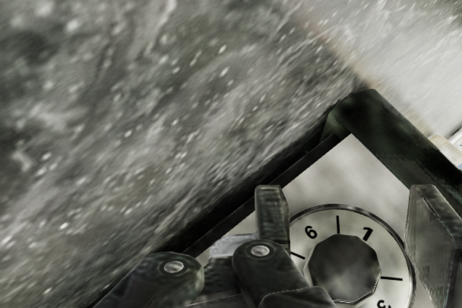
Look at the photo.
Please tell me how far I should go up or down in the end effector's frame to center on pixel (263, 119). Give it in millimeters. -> Up by 25 mm
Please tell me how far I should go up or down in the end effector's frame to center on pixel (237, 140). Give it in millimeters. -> Up by 20 mm
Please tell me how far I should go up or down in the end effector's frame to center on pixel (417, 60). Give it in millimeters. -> Up by 27 mm
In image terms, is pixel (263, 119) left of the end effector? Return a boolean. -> True
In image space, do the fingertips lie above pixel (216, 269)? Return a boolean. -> True
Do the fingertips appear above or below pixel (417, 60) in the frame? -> Below
